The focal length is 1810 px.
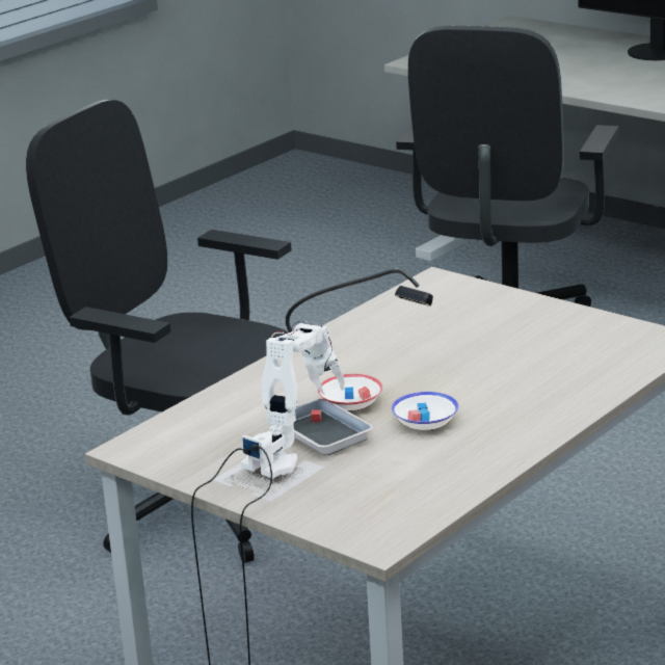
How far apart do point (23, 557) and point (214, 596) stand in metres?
0.579

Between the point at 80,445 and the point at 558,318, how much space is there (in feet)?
5.802

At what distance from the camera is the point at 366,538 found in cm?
340.1

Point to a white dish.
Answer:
[442, 411]

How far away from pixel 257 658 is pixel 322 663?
162 millimetres

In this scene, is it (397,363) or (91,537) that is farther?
(91,537)

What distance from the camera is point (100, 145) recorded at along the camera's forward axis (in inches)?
188.02

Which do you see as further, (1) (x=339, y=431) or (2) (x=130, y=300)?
(2) (x=130, y=300)

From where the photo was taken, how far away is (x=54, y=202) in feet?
15.176

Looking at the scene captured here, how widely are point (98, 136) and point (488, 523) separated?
146.3 centimetres

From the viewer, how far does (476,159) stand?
17.942ft

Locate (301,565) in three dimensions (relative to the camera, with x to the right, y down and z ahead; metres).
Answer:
(-0.080, 0.609, 4.728)

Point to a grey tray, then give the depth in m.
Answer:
(348, 428), 3.804 m

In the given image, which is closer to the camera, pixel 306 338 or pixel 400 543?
pixel 400 543

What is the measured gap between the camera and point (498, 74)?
5.287 meters

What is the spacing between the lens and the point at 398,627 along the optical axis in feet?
11.188

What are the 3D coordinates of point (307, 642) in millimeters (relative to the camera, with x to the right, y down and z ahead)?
(-62, 754, 4405)

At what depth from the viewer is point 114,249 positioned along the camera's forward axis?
4834 mm

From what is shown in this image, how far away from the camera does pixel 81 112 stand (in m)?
4.709
